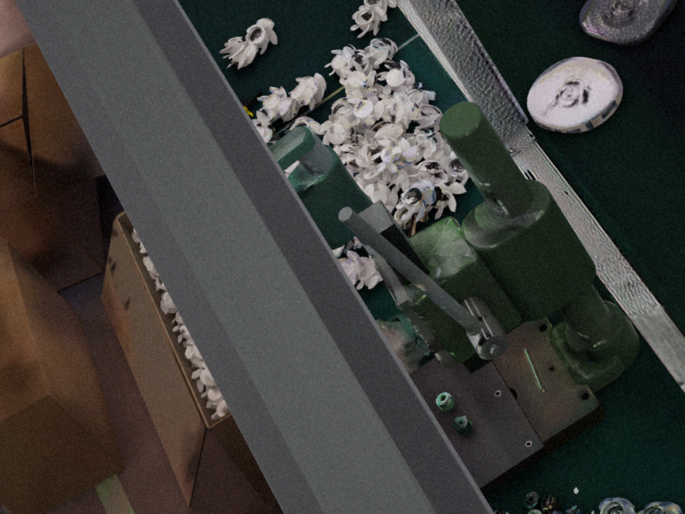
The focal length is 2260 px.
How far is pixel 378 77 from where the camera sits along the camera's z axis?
2925 mm

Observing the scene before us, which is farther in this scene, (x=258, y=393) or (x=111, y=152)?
(x=111, y=152)

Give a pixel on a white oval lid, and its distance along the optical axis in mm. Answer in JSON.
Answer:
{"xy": [566, 85], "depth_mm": 2794}

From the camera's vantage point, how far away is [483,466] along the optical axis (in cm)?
249.1

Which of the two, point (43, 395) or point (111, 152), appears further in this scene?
point (43, 395)

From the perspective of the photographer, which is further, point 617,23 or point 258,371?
point 617,23

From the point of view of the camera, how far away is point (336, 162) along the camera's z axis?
7.931ft

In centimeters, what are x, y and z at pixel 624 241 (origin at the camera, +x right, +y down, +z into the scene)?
(33.0, -1.8, 264.0)

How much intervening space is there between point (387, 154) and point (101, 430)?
3.766 feet

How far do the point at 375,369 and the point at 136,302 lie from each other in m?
2.54

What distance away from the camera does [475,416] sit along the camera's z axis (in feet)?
8.31

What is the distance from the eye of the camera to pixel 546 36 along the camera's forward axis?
2881 millimetres

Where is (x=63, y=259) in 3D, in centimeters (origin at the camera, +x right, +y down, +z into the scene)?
(-49.8, 0.4, 402.3)

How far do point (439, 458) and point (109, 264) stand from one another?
107.05 inches

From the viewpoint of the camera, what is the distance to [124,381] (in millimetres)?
3893

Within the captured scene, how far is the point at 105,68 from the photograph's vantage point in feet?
4.00

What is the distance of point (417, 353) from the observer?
2.63 m

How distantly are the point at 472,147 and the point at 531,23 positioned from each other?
0.70 metres

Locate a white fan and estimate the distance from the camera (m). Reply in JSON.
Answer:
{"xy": [393, 162], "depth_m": 2.794}
